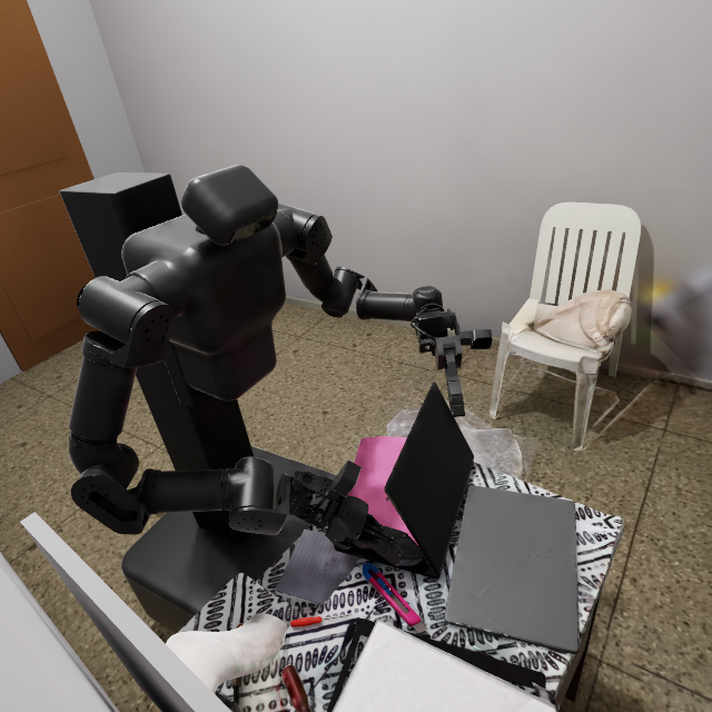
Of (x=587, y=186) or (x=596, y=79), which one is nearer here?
(x=596, y=79)

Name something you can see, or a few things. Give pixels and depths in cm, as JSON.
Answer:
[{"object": "black laptop", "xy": [431, 474], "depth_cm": 102.0}, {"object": "grey closed laptop", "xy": [521, 571], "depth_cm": 95.8}, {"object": "dark red screwdriver", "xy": [300, 693], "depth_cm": 80.8}, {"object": "black screen bezel", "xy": [520, 674], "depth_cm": 81.5}]

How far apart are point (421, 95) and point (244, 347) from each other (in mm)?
1770

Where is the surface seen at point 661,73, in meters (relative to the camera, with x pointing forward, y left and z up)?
(1.812, -1.082, 0.999)

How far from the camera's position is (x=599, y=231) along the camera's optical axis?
211.7 cm

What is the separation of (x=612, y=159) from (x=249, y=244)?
5.604 ft

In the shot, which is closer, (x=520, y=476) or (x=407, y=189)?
(x=520, y=476)

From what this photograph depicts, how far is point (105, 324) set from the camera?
0.805 m

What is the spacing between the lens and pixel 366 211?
9.093 ft

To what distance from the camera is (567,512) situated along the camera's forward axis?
1057 millimetres

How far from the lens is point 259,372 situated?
3.717 ft

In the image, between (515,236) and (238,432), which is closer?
(238,432)

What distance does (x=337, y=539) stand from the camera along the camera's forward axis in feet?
3.115

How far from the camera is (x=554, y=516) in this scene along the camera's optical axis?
105.1cm

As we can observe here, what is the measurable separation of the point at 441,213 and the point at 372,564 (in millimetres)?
1941

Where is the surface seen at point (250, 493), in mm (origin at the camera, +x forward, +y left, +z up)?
(909, 187, -244)

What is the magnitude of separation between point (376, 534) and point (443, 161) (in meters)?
1.938

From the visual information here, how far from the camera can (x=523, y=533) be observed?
3.367 ft
